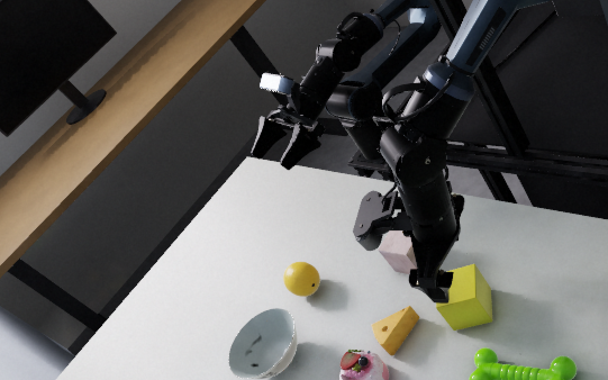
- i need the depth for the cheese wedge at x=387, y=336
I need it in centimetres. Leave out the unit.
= 89.6
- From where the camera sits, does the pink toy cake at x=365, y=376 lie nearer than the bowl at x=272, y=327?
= yes
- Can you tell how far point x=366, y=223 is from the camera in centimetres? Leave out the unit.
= 79.5
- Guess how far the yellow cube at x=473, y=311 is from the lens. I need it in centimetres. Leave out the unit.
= 83.6
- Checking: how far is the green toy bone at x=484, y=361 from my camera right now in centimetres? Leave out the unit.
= 77.9
